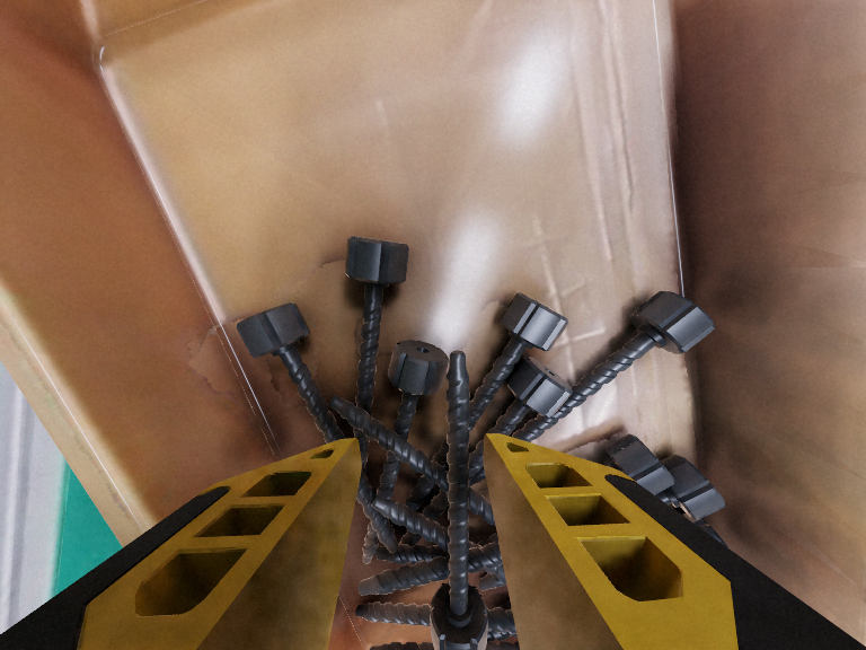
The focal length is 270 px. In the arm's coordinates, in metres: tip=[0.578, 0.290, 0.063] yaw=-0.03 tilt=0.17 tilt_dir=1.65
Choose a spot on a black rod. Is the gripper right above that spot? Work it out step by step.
Black rod: pixel (664, 323)
Spot straight below the gripper: (424, 382)
Error right in the image ≈ 0.102 m
Error up in the image ≈ 0.033 m
Image right, in the arm's axes = (cos(yaw), sin(yaw)) = (cos(-0.03), sin(-0.03)) = (1.000, -0.030)
Image up, in the arm's axes = (-sin(yaw), cos(yaw)) = (0.030, 1.000)
Move = error right × image right + error up × image up = 0.102 × (1.000, -0.030) + 0.033 × (0.030, 1.000) = (0.103, 0.030) m
Goal = tip + move = (0.578, 0.290) + (0.103, 0.030) = (0.681, 0.320) m
Distance to move = √(0.103² + 0.030²) = 0.107 m
Lined up (within 0.02 m)? 0.107 ≥ 0.02, so no
